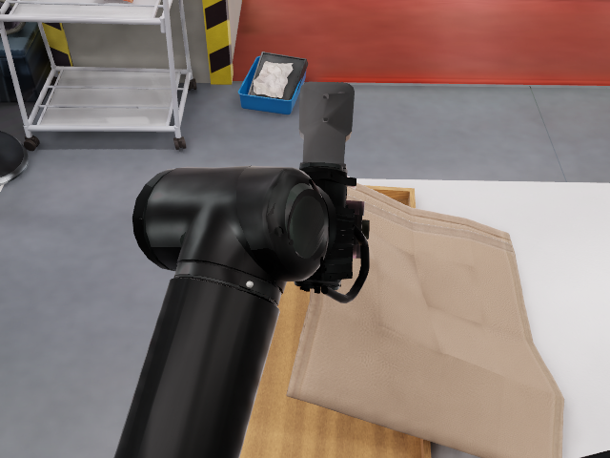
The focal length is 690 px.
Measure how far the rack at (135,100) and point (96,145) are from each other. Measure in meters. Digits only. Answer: 0.22
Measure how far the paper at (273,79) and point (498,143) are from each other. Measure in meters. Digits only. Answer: 0.89
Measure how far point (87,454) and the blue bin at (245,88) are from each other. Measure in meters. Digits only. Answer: 1.54
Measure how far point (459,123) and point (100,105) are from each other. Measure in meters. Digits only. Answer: 1.34
